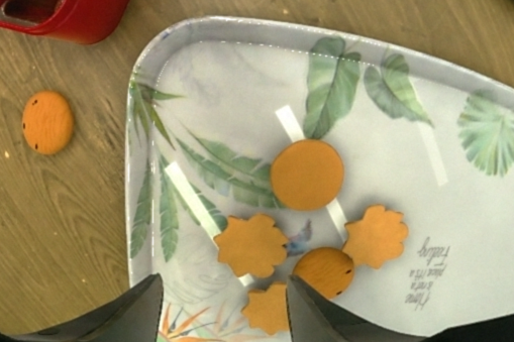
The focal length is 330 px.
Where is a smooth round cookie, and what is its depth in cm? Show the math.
Location: (311, 168)
Endpoints: (269, 175), (344, 175)
Apparent span = 344 - 269 = 75 px
True span: about 4.3 cm
Depth = focal length * true span / apparent span = 330 * 4.3 / 75 = 18.9 cm
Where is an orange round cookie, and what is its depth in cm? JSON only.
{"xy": [49, 118], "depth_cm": 17.6}
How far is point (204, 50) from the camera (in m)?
0.165
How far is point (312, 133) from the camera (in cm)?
18.2
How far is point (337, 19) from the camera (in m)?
0.160
